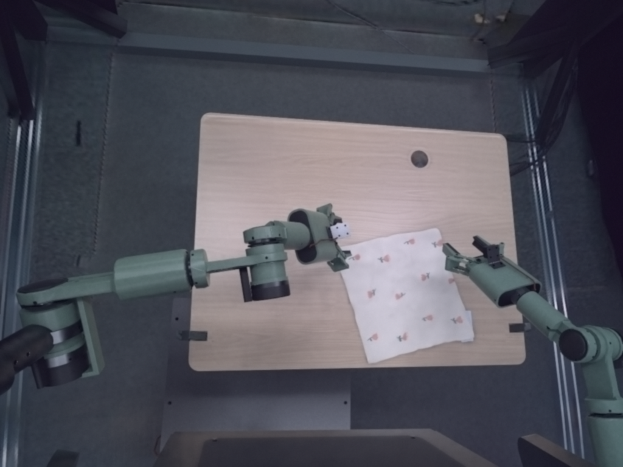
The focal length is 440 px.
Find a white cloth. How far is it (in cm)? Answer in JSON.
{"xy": [387, 295], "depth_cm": 103.5}
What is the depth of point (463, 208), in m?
1.116
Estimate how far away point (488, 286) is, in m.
0.836
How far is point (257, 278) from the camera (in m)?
0.615
